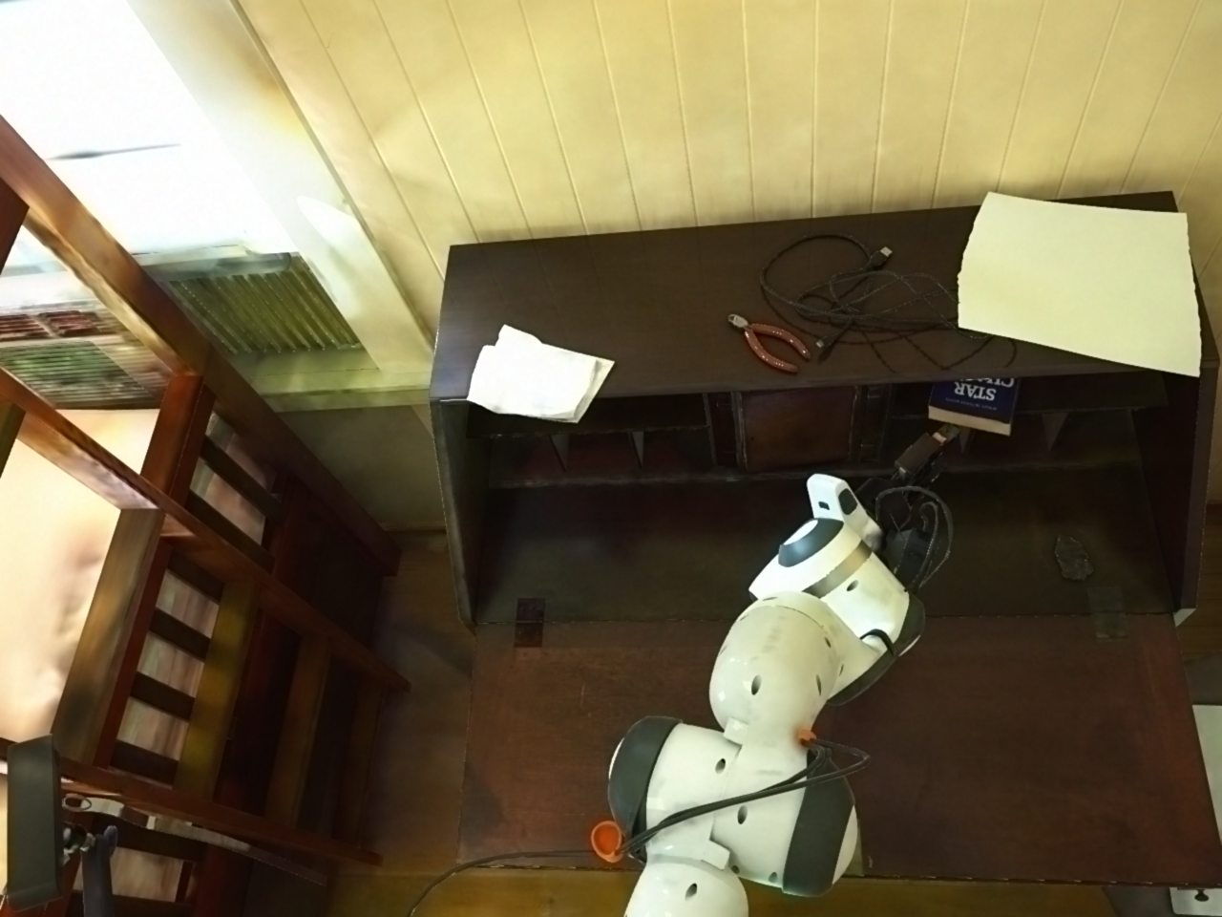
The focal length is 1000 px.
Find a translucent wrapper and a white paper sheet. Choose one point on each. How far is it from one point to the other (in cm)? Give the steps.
Translucent wrapper: at (1071, 562), depth ≈ 137.5 cm
White paper sheet: at (1081, 270), depth ≈ 129.1 cm
Gap across the image ≈ 38.7 cm
Depth gap = 137.5 − 129.1 = 8.4 cm
Distance = √(gap across the image² + depth gap²) = √(38.7² + 8.4²) = 39.6 cm
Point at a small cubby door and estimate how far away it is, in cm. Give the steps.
Pixel: (812, 424)
Edges: (743, 432), (850, 423)
Apparent size = √((850 − 743)² + (432 − 423)²) = 107 px
Actual size ≈ 15.1 cm
Depth = focal length × actual size ÷ apparent size = 1000 × 15.1 ÷ 107 = 141.1 cm
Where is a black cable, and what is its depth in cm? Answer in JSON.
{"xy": [828, 340], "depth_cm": 128.7}
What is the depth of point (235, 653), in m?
1.602
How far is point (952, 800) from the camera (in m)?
1.275
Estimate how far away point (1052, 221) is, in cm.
133.5
